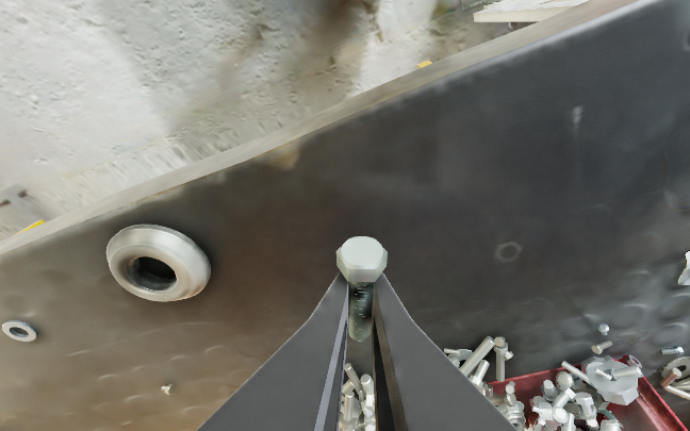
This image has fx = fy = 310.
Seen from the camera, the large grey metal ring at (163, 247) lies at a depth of 6.2 in.
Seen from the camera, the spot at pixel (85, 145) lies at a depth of 48.6 in.
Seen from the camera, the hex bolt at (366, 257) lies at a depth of 3.6 in.
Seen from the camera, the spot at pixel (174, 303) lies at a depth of 7.6 in.
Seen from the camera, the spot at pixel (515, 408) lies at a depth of 8.3 in.
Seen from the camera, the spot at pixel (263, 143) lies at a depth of 6.3 in.
